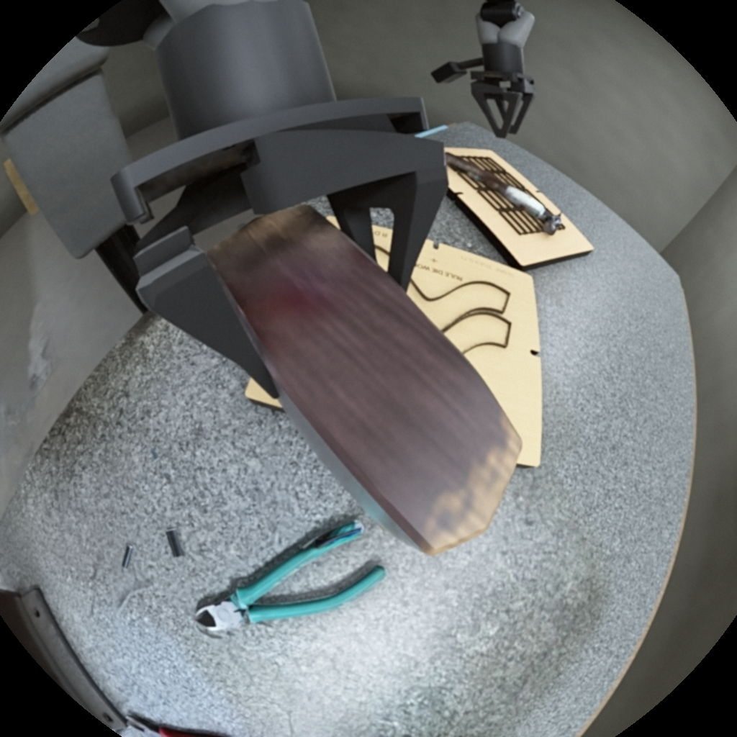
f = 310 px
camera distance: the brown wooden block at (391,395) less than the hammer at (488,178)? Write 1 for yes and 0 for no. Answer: 1
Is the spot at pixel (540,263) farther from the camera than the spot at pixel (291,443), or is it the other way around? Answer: The spot at pixel (540,263), by depth.
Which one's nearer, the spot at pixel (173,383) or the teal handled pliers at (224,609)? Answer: Closer: the teal handled pliers at (224,609)
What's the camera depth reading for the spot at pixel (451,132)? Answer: About 0.56 m.
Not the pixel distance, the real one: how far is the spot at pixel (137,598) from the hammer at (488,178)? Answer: 0.68 m
